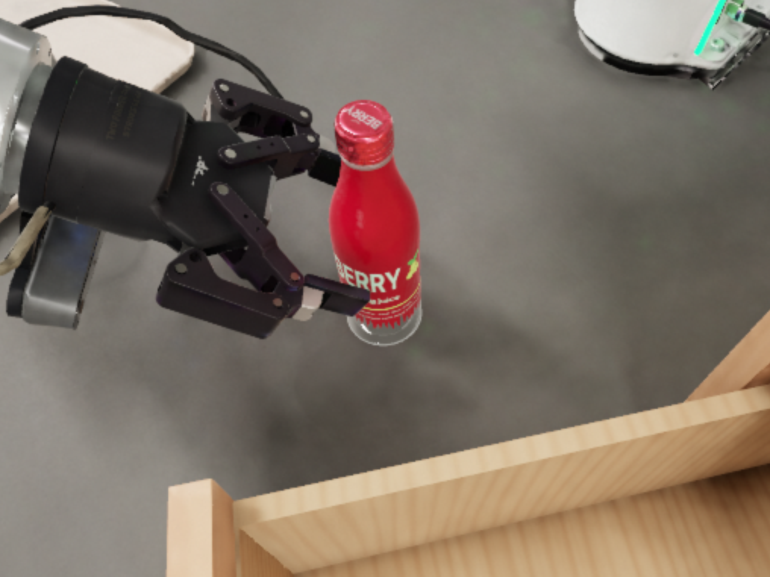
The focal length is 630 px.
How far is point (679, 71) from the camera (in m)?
0.595
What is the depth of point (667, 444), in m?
0.285
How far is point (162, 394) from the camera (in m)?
0.419
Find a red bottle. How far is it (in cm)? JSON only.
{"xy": [373, 196], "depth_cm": 32.1}
